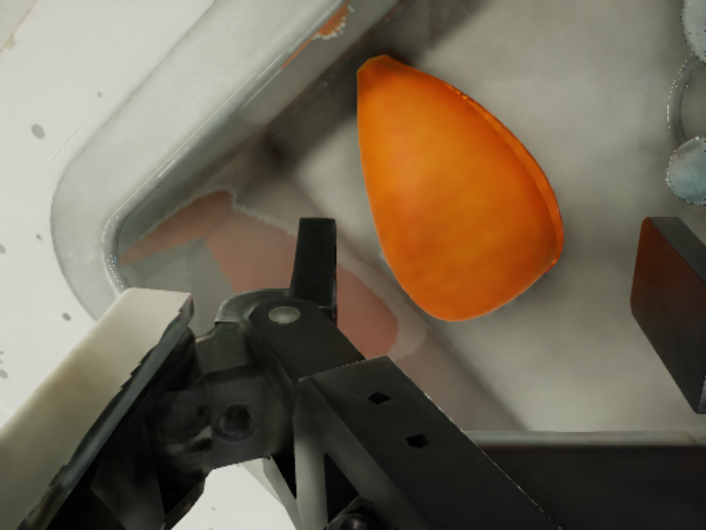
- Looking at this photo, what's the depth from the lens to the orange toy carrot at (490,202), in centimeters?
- Looking through the camera, the orange toy carrot at (490,202) is about 20.2 centimeters away.
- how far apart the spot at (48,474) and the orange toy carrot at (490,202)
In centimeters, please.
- Straight-line distance, the spot at (48,474) to the orange toy carrot at (490,202): 13.9 centimeters.
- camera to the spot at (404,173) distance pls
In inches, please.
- The spot at (404,173) lies at roughly 7.8 inches from the camera.
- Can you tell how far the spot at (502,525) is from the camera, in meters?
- Measured from the camera, the spot at (502,525) is 0.077 meters away.
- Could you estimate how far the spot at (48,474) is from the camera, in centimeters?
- In this image, the depth of the spot at (48,474) is roughly 8.4 centimeters.
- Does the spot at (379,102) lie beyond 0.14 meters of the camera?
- Yes
